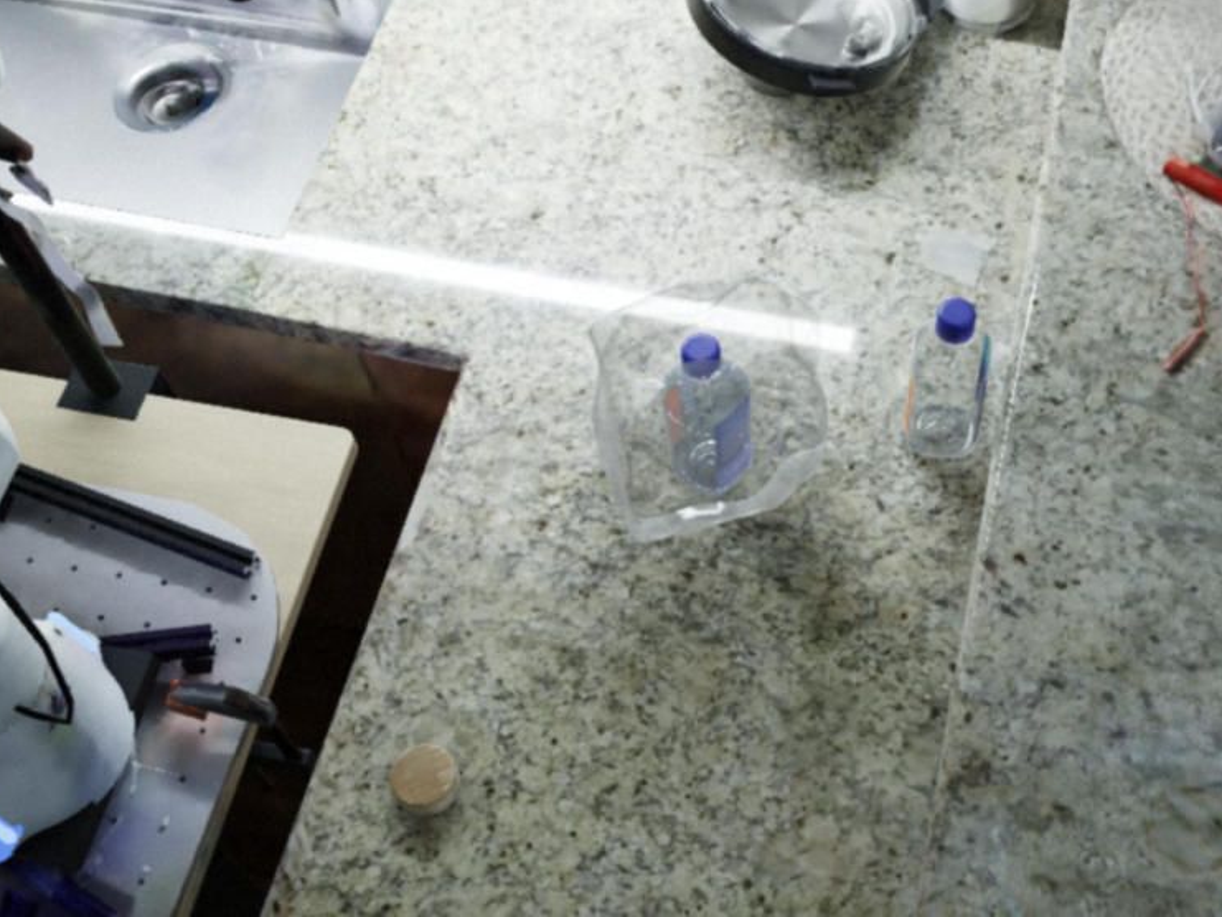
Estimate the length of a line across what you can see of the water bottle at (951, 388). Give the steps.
Physical size ~ 6.2 cm
Opposite edges: (908, 384), (985, 392)
Size in pixels = sqrt((985 - 908)**2 + (392 - 384)**2) = 77 px
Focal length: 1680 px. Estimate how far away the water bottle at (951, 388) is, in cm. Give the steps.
Distance from the camera = focal length * physical size / size in pixels = 1680 * 6.2 / 77 = 135.3 cm
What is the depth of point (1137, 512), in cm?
127.6
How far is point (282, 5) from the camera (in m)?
1.896
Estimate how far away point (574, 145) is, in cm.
161.8
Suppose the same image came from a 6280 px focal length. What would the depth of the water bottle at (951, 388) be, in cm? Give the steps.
Distance from the camera = focal length * physical size / size in pixels = 6280 * 6.2 / 77 = 505.7 cm
